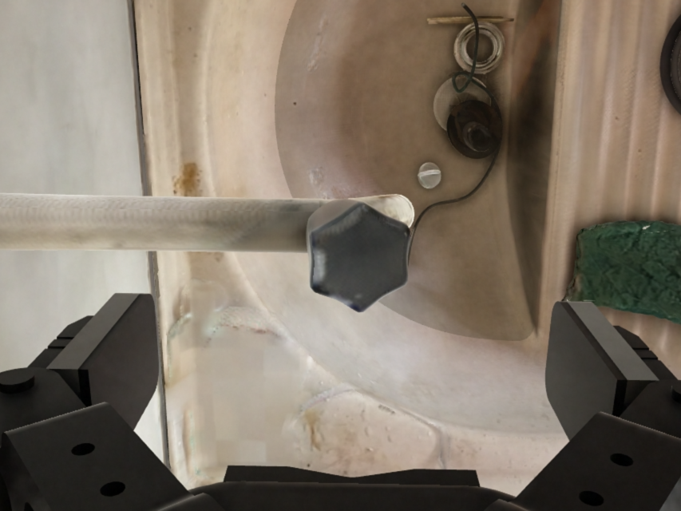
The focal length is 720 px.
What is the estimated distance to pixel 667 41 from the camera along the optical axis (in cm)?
54.3

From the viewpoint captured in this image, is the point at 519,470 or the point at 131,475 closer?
the point at 131,475

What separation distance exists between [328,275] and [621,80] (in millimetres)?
461

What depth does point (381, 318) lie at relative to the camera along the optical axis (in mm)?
645

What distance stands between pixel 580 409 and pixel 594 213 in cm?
50.6

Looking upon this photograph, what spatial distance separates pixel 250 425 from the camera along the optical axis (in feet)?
1.835

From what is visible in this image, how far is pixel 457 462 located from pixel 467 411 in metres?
0.043

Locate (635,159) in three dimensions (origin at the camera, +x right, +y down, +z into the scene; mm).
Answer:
(241, -78, 581)

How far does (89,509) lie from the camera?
71 mm

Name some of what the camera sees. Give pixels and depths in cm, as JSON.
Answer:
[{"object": "tap knob", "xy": [358, 239], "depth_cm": 19.7}, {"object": "green sponge", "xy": [638, 250], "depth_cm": 58.1}]

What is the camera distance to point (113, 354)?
124mm

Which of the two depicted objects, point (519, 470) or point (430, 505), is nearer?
point (430, 505)

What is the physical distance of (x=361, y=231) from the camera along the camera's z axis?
0.196 metres

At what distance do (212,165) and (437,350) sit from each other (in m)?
0.269

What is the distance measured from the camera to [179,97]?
0.490m

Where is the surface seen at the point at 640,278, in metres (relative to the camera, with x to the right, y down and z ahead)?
(0.243, 0.018, 0.578)

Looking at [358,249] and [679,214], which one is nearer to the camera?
[358,249]

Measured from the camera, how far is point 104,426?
85 millimetres
